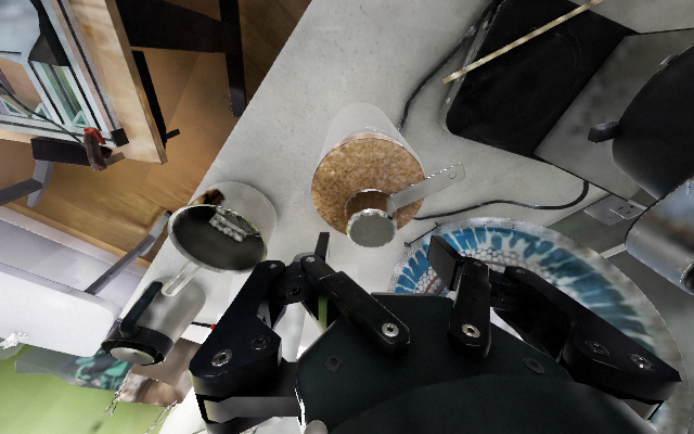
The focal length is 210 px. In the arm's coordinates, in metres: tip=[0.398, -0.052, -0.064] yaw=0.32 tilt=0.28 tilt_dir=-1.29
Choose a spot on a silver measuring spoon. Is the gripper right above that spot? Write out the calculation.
Silver measuring spoon: at (373, 226)
Spot straight below the gripper: (374, 221)
Gap right in the picture ~ 0.001 m
Gap up in the picture ~ -0.004 m
Picture right, in the arm's axes = (cos(yaw), sin(yaw)) = (cos(0.32), sin(0.32)) = (0.949, 0.315)
Picture up, in the arm's axes = (-sin(yaw), cos(yaw)) = (-0.315, 0.949)
Move = gap right * picture right + gap up * picture up = 0.001 * (0.949, 0.315) + (-0.004) * (-0.315, 0.949) = (0.002, -0.003) m
New position = tip + move = (0.398, -0.052) + (0.002, -0.003) = (0.400, -0.055) m
Distance to move = sqrt(0.002**2 + (-0.003)**2) = 0.004 m
Lined up (within 0.02 m)? 0.004 < 0.02, so yes
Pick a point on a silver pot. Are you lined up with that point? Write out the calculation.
Silver pot: at (218, 246)
Spot straight below the gripper: (374, 221)
Gap right in the picture ~ -0.299 m
Gap up in the picture ~ -0.229 m
Picture right, in the arm's axes = (cos(yaw), sin(yaw)) = (cos(0.32), sin(0.32)) = (0.949, 0.315)
Picture up, in the arm's axes = (-sin(yaw), cos(yaw)) = (-0.315, 0.949)
Move = gap right * picture right + gap up * picture up = -0.299 * (0.949, 0.315) + (-0.229) * (-0.315, 0.949) = (-0.212, -0.312) m
New position = tip + move = (0.398, -0.052) + (-0.212, -0.312) = (0.186, -0.364) m
Distance to move = sqrt((-0.212)**2 + (-0.312)**2) = 0.377 m
Lined up (within 0.02 m)? 0.377 >= 0.02, so no
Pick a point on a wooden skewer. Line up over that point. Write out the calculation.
Wooden skewer: at (534, 35)
Spot straight below the gripper: (374, 221)
Gap right in the picture ~ 0.204 m
Gap up in the picture ~ 0.152 m
Picture right, in the arm's axes = (cos(yaw), sin(yaw)) = (cos(0.32), sin(0.32)) = (0.949, 0.315)
Picture up, in the arm's axes = (-sin(yaw), cos(yaw)) = (-0.315, 0.949)
Move = gap right * picture right + gap up * picture up = 0.204 * (0.949, 0.315) + 0.152 * (-0.315, 0.949) = (0.146, 0.209) m
New position = tip + move = (0.398, -0.052) + (0.146, 0.209) = (0.544, 0.157) m
Distance to move = sqrt(0.146**2 + 0.209**2) = 0.255 m
Lined up to begin with (within 0.02 m)? 0.255 >= 0.02, so no
